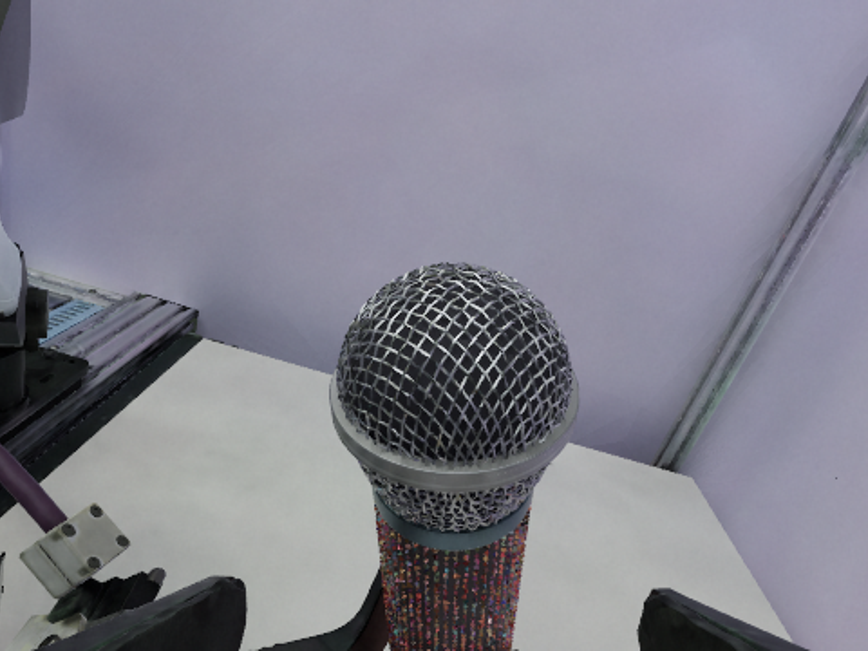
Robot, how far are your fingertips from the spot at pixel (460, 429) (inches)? Close to 1 inch.
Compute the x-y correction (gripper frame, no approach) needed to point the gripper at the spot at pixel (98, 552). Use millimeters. To center the spot at pixel (98, 552) on the tool axis, the gripper moves 103 millimeters to the left and 50 millimeters down.
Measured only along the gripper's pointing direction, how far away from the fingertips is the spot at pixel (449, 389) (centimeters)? About 1 centimeter.
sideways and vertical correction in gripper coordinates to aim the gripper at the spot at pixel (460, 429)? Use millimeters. You'd move 4 millimeters to the right and 28 millimeters up.
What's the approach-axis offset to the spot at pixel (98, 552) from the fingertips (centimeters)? That'd be 5 centimeters.
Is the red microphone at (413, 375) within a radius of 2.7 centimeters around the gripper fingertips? No
